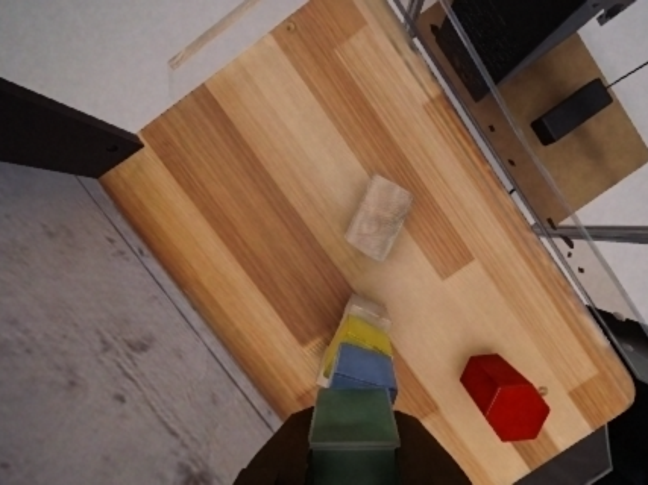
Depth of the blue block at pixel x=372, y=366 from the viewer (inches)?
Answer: Its depth is about 5 inches.
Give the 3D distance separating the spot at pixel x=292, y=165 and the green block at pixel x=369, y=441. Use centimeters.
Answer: Estimated: 17 centimeters.
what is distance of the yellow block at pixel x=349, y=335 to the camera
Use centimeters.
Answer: 13 centimeters.
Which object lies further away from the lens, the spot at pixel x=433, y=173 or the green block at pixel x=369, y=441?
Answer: Probably the spot at pixel x=433, y=173.
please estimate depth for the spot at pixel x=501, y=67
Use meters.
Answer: It's about 0.40 meters away.
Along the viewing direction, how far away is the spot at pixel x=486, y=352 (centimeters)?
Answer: 19 centimeters, roughly.
